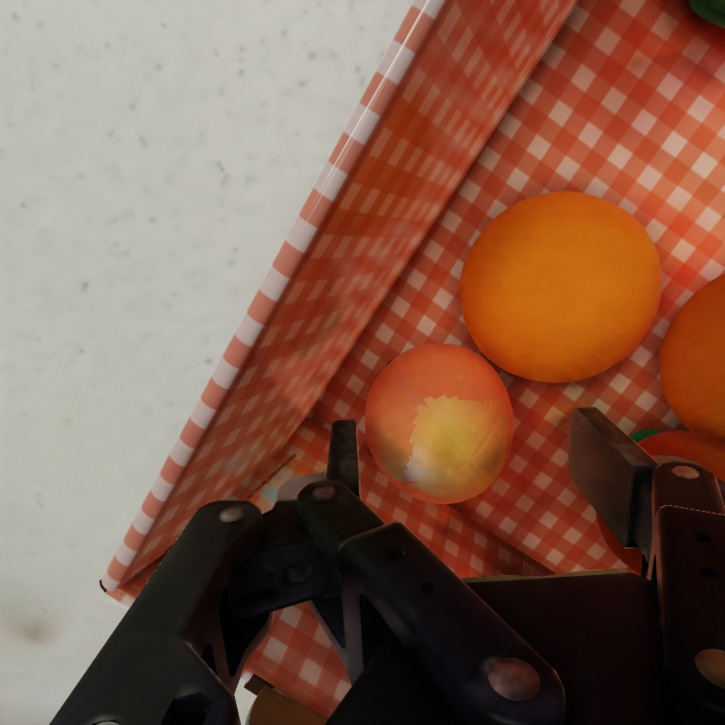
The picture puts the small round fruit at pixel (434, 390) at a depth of 155 millimetres.
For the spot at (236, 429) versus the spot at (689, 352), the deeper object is the spot at (689, 352).
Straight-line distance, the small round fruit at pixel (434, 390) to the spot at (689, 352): 74 millimetres.
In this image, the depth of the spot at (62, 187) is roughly 208 millimetres.
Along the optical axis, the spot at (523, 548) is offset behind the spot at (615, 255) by 61 millimetres.
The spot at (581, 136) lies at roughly 166 millimetres from the camera.
